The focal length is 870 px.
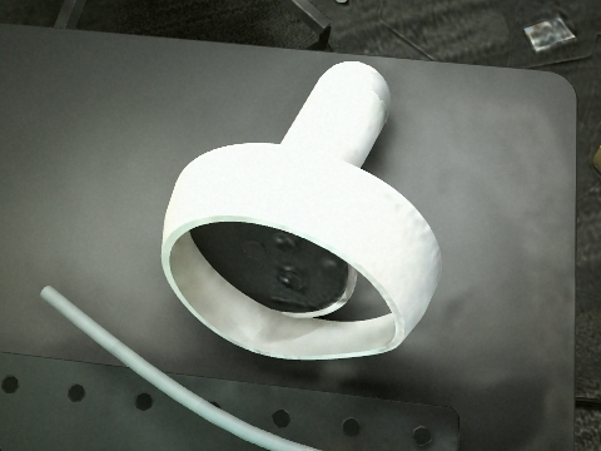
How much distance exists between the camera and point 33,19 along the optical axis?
131.3cm

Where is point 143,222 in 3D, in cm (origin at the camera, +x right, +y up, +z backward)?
(-6.5, 0.1, -36.2)

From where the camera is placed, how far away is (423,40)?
1.276 meters

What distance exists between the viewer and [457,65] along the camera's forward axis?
38.5 centimetres

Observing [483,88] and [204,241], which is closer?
[204,241]

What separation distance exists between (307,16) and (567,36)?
38.8 centimetres

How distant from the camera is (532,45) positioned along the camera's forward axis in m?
1.266

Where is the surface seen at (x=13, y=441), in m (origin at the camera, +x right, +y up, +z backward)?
(-0.105, -0.079, -0.317)

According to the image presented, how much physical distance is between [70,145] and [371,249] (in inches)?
6.72

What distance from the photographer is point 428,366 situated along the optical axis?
33.6 cm

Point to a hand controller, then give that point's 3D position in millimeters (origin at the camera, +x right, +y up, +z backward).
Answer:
[288, 206], at (-4, 6, -259)

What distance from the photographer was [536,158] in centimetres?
36.7

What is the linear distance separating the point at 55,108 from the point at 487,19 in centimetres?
101.2

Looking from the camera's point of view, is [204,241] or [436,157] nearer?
[204,241]

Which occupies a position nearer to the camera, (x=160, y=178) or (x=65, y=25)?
(x=160, y=178)

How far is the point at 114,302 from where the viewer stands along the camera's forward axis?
349 millimetres

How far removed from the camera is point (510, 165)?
1.202ft

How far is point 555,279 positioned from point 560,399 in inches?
1.85
